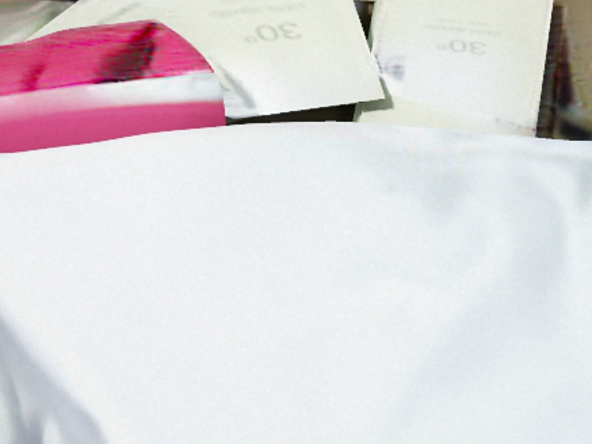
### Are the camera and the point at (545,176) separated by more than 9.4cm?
yes

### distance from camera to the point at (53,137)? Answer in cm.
22.1cm

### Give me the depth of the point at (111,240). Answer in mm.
194mm

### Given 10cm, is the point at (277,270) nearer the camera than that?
no

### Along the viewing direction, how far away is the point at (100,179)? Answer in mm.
199mm

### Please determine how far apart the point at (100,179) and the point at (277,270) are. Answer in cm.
4.5cm

